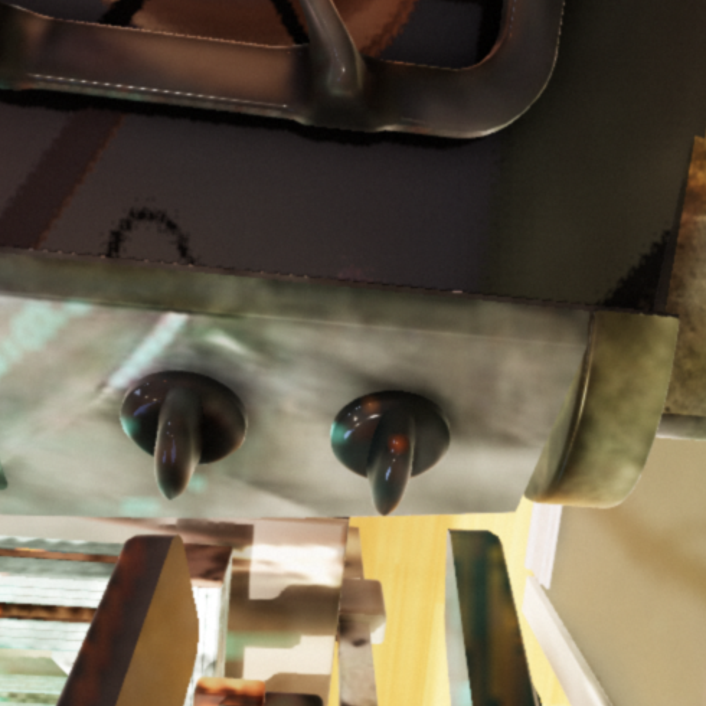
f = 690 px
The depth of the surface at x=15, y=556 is 34 centimetres.
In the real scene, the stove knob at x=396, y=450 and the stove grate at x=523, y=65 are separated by 13 centimetres, point to point.
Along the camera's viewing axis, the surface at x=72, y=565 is 33 centimetres out.
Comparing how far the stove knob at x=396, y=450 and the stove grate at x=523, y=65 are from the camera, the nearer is the stove grate.
